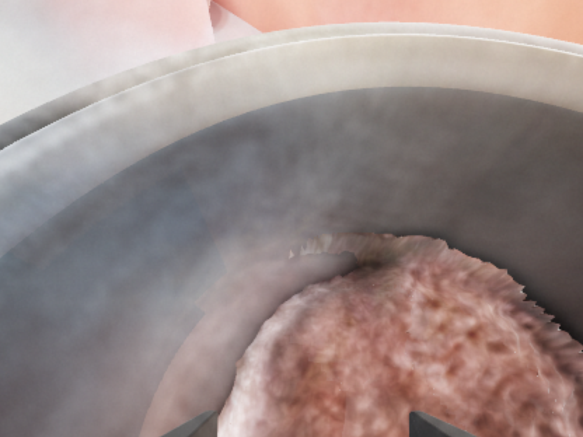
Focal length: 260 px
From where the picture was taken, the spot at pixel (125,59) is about 4.2 inches away.
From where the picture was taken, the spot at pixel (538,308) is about 4.8 inches away.
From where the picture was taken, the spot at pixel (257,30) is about 17.8 inches away.
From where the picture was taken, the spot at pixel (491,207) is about 4.4 inches away.
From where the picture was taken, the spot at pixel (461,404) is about 4.4 inches away.
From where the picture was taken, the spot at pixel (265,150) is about 3.2 inches away.
